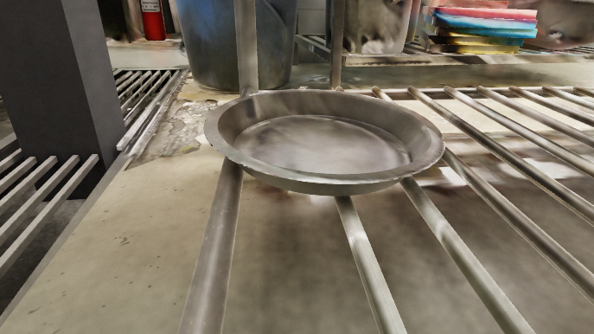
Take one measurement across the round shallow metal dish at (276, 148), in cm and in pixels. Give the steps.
Physical size ≈ 24.1 cm
Edge pixels: (205, 134), (444, 151)
Size in pixels = √((444 - 205)² + (151 - 134)²) = 240 px
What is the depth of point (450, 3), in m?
0.995
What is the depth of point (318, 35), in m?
1.418
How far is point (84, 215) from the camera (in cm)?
46.5
